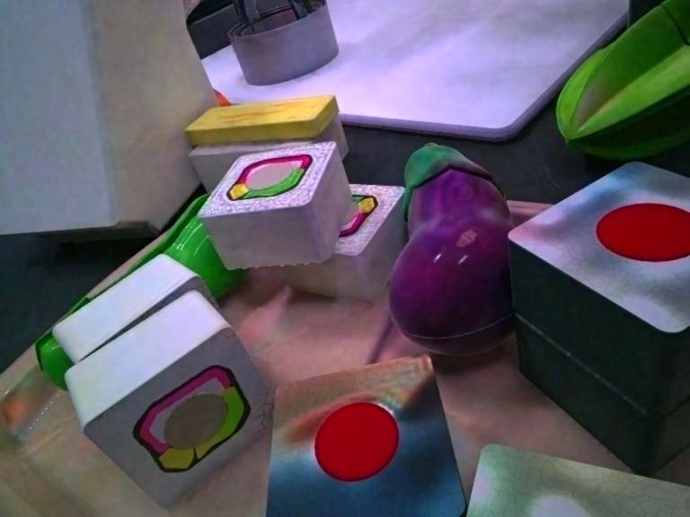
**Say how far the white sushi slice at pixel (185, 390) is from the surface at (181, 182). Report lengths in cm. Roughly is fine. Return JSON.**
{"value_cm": 16}

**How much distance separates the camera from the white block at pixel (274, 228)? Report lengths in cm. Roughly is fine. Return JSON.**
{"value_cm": 14}

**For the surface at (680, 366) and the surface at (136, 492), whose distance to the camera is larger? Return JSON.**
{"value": "surface at (136, 492)"}

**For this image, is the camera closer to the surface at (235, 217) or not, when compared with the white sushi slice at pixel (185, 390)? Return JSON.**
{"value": false}

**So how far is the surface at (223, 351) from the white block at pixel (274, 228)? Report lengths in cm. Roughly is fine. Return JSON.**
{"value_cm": 4}

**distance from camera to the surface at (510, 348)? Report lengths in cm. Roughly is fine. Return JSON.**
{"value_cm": 13}

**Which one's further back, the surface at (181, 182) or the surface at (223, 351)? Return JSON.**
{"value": "surface at (181, 182)"}

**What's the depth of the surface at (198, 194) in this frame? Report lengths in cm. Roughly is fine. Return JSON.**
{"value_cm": 27}

